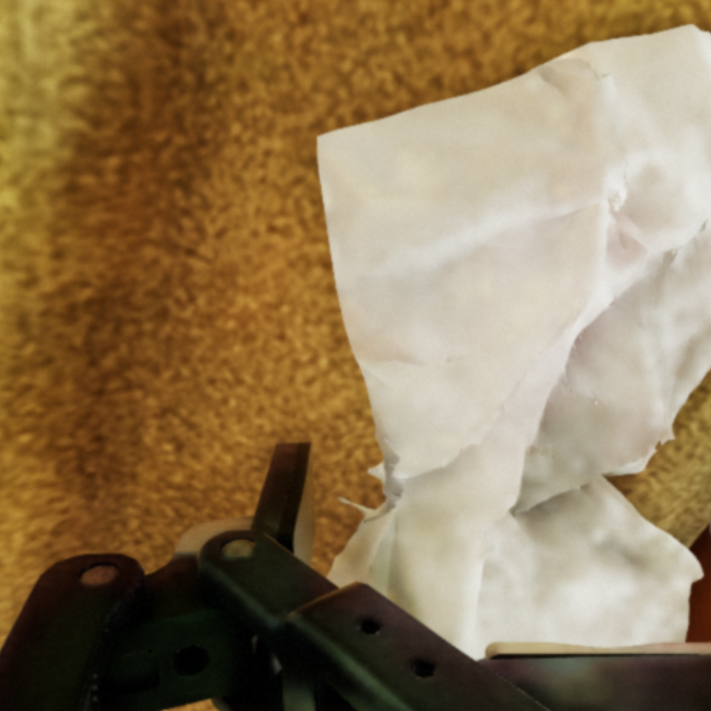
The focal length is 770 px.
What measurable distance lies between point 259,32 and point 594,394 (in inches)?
3.59

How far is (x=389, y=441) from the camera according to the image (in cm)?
11.8

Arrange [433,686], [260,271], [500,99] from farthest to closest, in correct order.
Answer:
[260,271] → [500,99] → [433,686]

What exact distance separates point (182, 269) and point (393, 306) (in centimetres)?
6.1

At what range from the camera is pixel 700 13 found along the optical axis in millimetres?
139

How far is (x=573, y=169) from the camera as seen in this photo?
115 millimetres

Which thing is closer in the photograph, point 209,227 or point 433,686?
point 433,686

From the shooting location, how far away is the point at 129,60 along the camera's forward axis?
0.138 metres

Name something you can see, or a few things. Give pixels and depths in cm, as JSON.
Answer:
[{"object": "white napkin", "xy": [534, 363], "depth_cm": 12.3}]

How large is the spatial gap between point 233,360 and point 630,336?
8.3 cm

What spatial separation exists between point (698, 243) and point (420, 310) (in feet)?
0.180

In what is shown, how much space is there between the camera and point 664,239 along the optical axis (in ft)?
0.404

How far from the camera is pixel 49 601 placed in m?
0.098

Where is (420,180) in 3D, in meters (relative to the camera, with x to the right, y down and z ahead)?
(0.010, -0.026, 0.115)

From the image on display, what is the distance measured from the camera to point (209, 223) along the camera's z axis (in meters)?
0.158

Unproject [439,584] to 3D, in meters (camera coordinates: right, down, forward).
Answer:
(0.014, 0.038, 0.126)

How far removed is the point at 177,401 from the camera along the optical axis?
173 millimetres

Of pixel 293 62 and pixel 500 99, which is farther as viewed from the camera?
pixel 293 62
